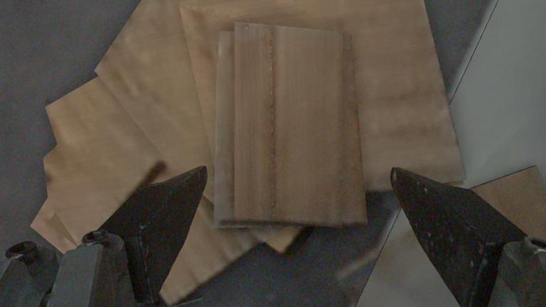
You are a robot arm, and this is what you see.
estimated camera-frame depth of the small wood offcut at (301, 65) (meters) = 0.178
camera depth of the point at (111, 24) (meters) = 0.202
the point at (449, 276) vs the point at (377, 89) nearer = point at (449, 276)
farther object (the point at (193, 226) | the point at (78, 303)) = point at (193, 226)
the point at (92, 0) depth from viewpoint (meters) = 0.202
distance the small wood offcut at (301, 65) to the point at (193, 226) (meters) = 0.117
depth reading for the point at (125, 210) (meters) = 0.082
